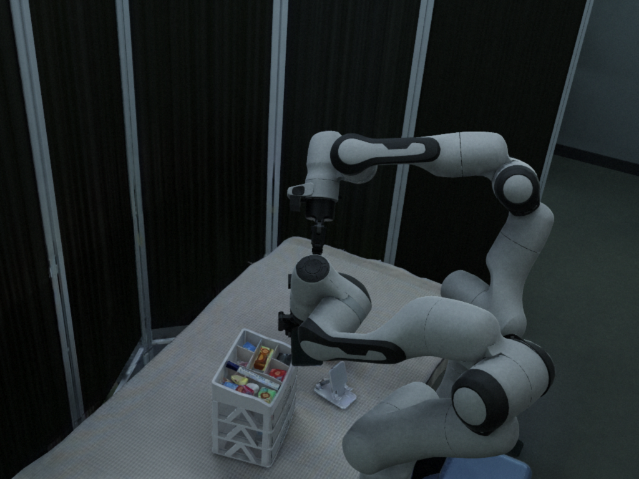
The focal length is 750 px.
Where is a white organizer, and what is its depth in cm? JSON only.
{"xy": [261, 430], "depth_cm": 179.8}
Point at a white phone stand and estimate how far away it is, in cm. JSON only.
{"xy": [325, 387], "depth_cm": 210.5}
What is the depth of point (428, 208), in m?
3.202
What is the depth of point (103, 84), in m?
2.381
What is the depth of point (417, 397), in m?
1.559
